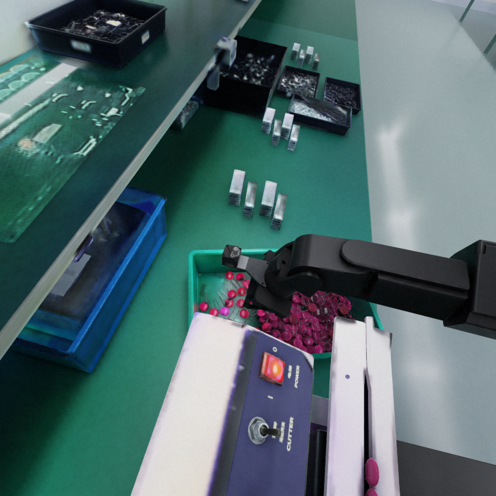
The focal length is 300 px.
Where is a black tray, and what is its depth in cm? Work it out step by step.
Location: (60, 41)
Edge pixels: (32, 34), (159, 34)
Size in the image = 159 − 32 = 127 px
Physical size ≈ 23.6 cm
Depth = focal length × physical size / size in the image = 300 × 23.6 / 127 = 55.7 cm
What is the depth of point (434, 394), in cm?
128.4
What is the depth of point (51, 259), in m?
0.295
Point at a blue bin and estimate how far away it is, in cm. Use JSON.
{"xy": [89, 333], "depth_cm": 46.3}
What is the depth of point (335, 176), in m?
0.930
